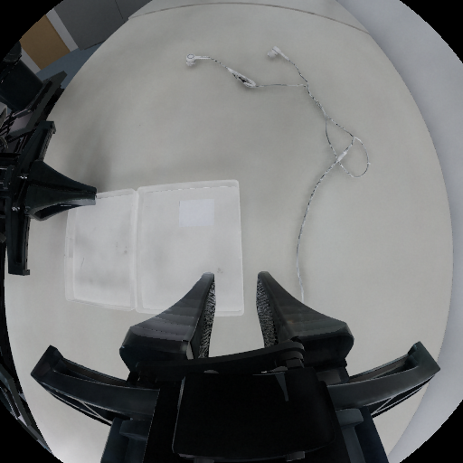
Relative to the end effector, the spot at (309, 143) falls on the right.
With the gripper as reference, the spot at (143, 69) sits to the left.
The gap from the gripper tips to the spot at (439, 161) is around 37 cm.
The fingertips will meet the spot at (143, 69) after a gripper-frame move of 14 cm to the left, 24 cm up and 18 cm forward.
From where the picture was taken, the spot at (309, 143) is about 18 cm away.
